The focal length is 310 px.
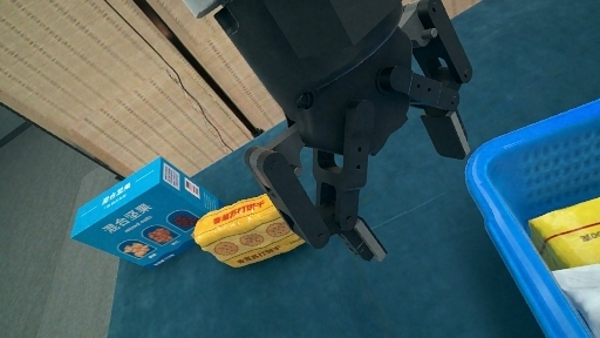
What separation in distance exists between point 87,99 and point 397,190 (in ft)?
3.032

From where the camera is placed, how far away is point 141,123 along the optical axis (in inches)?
39.69

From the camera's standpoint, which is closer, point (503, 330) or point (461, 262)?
point (503, 330)

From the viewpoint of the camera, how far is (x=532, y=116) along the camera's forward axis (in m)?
0.371

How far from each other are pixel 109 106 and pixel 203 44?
1.111 feet

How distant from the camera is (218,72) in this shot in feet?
3.267

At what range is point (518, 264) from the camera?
0.692ft

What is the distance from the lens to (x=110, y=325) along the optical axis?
0.496 meters

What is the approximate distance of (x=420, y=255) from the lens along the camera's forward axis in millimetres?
343

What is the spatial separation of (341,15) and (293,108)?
0.079 m

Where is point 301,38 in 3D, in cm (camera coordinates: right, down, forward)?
(0.0, -3.5, 8.3)

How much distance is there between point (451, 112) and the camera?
197 millimetres

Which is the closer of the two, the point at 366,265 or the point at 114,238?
the point at 366,265

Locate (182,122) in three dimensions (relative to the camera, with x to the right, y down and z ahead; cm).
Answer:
(-40.1, -15.8, 106.3)

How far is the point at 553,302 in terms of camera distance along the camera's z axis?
7.57 inches

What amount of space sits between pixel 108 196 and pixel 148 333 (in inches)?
8.15
